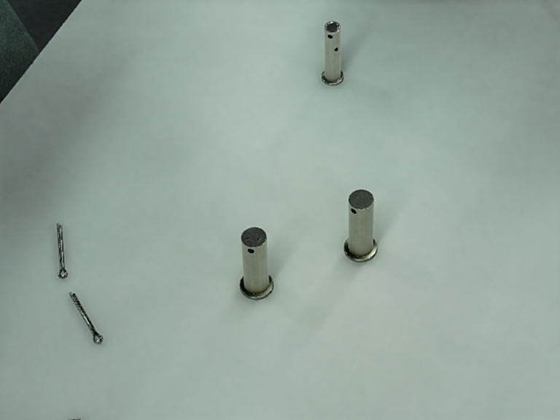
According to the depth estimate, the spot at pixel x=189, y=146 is 1.68 m from the camera.
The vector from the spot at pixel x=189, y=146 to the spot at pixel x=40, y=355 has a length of 0.23 m.
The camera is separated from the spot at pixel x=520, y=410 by 1.52 m.
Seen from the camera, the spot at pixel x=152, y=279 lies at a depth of 1.60 m.
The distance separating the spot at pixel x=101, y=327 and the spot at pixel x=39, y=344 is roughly 0.05 m.
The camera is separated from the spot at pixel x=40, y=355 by 1.56 m.
